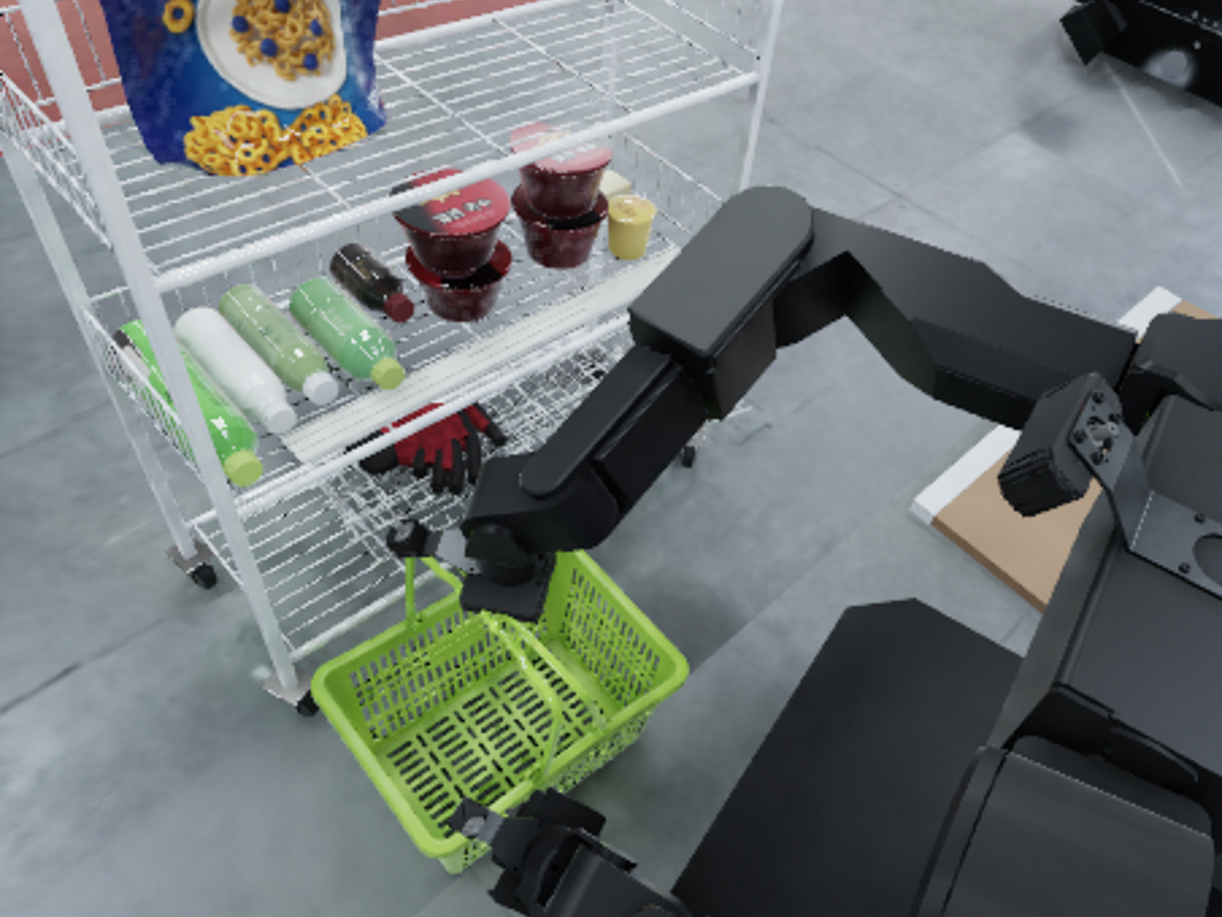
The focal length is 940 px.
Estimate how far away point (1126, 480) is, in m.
0.50
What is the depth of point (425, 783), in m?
1.14
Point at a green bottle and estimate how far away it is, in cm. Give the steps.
Pixel: (352, 344)
Edges: (322, 347), (360, 308)
Span in the image = √((360 − 322)² + (347 − 308)²) = 54 px
True span ≈ 5.9 cm
Distance = focal length × true span ÷ span in the image = 940 × 5.9 ÷ 54 = 102.7 cm
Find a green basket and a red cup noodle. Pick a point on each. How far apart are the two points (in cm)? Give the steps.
Green basket: pixel (669, 677), depth ≈ 110.2 cm
Red cup noodle: pixel (579, 236), depth ≈ 116.9 cm
Gap across the image ≈ 54.5 cm
Depth gap = 116.9 − 110.2 = 6.7 cm
Straight-line distance = √(gap across the image² + depth gap²) = √(54.5² + 6.7²) = 54.9 cm
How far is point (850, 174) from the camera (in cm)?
219.9
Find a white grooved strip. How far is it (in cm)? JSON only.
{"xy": [425, 382], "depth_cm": 103.9}
